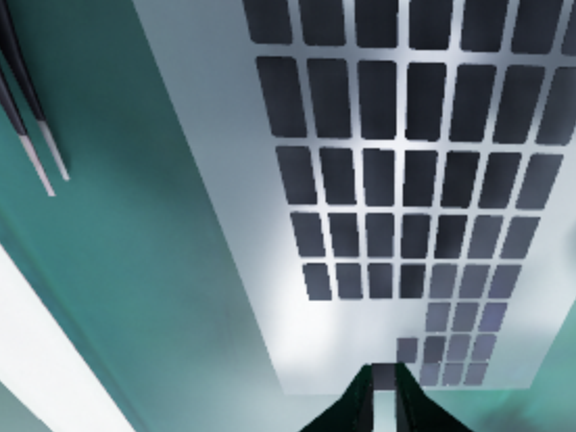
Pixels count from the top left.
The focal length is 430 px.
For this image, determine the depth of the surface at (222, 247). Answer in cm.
Roughly 14.5 cm
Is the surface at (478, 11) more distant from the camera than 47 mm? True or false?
True
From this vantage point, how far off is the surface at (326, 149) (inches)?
Roughly 4.4 in
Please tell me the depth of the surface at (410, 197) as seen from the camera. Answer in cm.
Roughly 11.6 cm
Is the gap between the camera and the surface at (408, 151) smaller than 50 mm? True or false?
False
